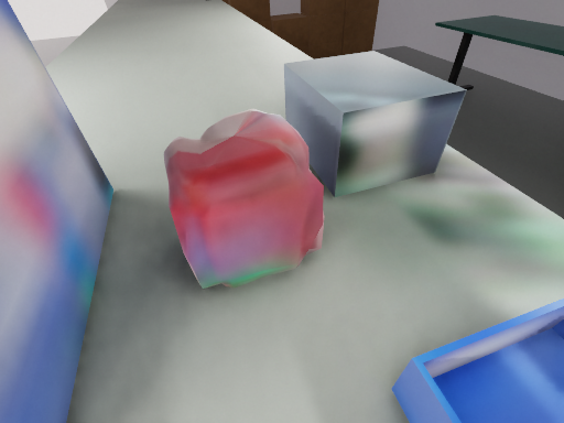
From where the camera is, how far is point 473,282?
0.623ft

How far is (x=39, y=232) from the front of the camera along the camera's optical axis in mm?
156

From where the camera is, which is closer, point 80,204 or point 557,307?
point 557,307

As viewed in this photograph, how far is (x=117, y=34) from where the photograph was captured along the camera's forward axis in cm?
91.1

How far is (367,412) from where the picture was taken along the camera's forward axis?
0.139m

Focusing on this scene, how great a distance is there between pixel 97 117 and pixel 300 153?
1.337 feet

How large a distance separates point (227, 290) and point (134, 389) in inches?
2.84

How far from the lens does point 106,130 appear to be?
0.389 metres

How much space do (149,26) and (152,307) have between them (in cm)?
113.7

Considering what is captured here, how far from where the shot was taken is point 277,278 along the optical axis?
0.199 m

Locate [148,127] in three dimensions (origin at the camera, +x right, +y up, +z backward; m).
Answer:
(-0.185, 0.116, -0.391)

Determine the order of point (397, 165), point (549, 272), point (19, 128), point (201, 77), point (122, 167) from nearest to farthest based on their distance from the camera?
point (19, 128) < point (549, 272) < point (397, 165) < point (122, 167) < point (201, 77)

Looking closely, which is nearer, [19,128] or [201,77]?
[19,128]

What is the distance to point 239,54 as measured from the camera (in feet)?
2.159

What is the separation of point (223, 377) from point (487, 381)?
137 millimetres

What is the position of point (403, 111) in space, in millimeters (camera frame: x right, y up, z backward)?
(96, 78, -223)

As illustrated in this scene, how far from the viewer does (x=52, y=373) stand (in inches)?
5.51

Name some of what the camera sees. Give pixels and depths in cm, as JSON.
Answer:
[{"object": "grey case", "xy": [345, 131], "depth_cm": 21.8}, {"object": "red bag", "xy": [227, 236], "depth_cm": 15.5}]
